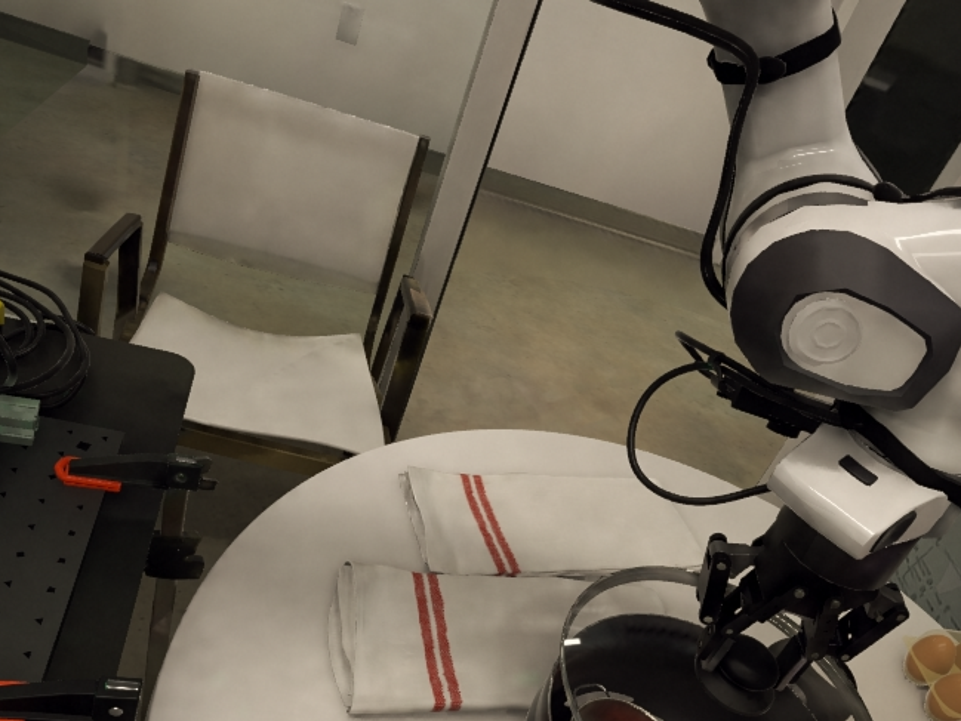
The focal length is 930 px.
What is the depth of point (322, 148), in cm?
168.6
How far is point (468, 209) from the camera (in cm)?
183.2
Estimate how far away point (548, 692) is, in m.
0.681
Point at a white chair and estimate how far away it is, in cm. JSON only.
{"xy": [330, 213], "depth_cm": 174.6}
